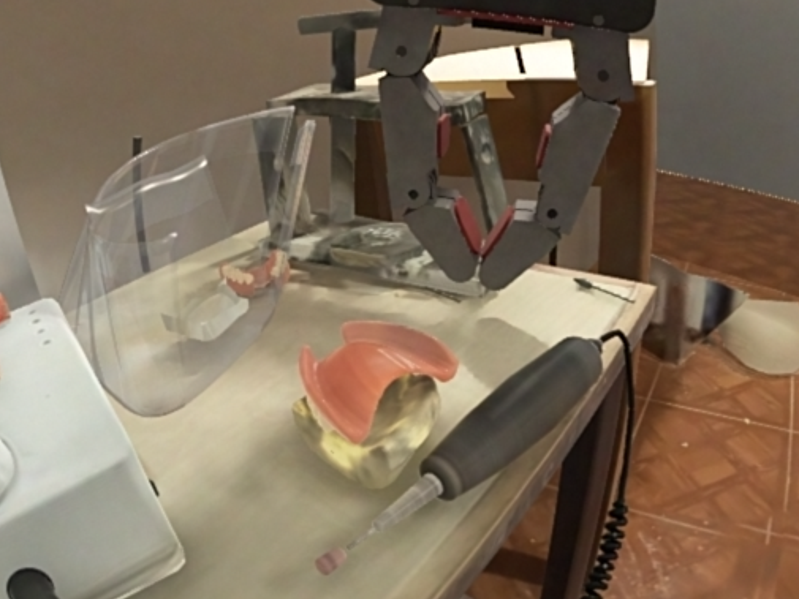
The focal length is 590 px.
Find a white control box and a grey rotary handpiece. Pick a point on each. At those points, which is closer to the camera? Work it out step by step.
White control box: at (102, 530), depth ≈ 18.0 cm
Grey rotary handpiece: at (524, 425), depth ≈ 22.2 cm
Comparison: 18.0 < 22.2
Answer: white control box
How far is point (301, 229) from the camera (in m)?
0.49
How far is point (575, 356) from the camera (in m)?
0.25
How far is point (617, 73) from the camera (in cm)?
24.7
